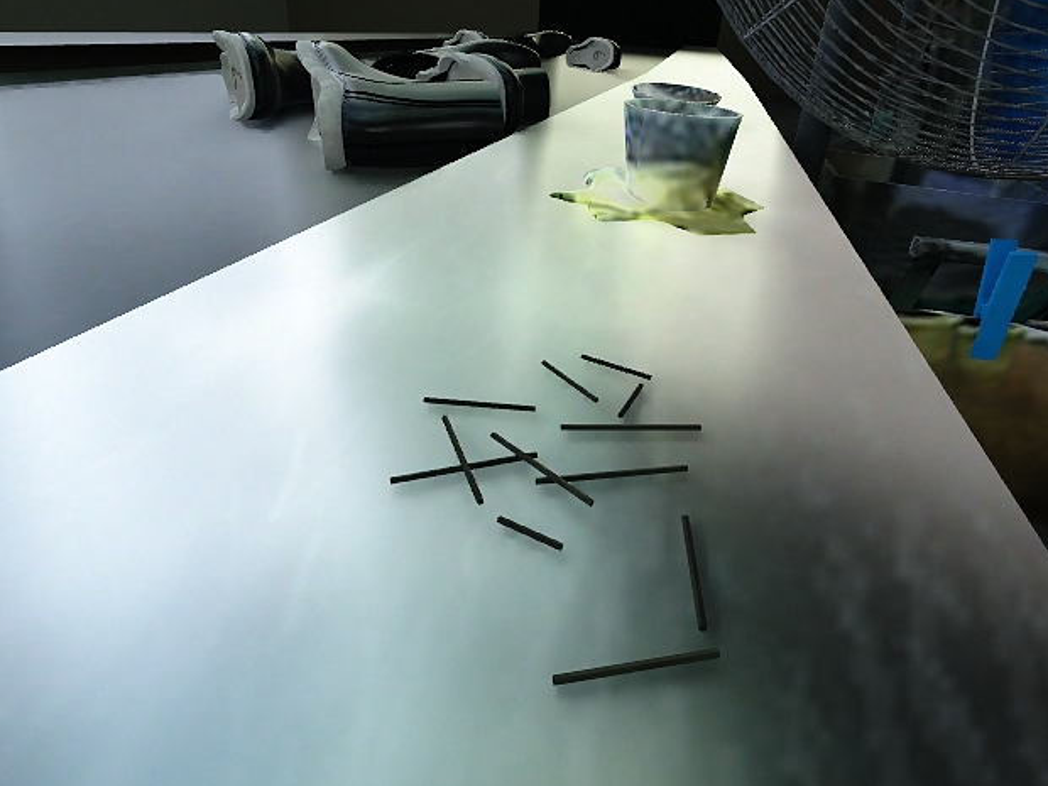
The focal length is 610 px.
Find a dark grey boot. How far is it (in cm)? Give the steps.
Pixel: (362, 105)
Opposite edges: (314, 105), (500, 98)
Apparent size = sqrt((500 - 314)**2 + (105 - 98)**2) = 186 px
True size ~ 14.1 cm
Depth = focal length * true size / apparent size = 610 * 14.1 / 186 = 46.2 cm
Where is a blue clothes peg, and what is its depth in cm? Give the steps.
Pixel: (1001, 289)
Opposite edges: (988, 359), (1016, 240)
Apparent size = sqrt((1016 - 988)**2 + (359 - 240)**2) = 122 px
True size ~ 6.3 cm
Depth = focal length * true size / apparent size = 610 * 6.3 / 122 = 31.5 cm
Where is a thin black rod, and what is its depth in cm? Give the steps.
Pixel: (712, 655)
Opposite edges: (552, 680), (719, 652)
Apparent size = sqrt((719 - 552)**2 + (680 - 652)**2) = 169 px
True size ~ 2.5 cm
Depth = focal length * true size / apparent size = 610 * 2.5 / 169 = 9.0 cm
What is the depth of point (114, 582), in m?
0.09
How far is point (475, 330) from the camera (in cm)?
17.8
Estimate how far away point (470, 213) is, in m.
0.28
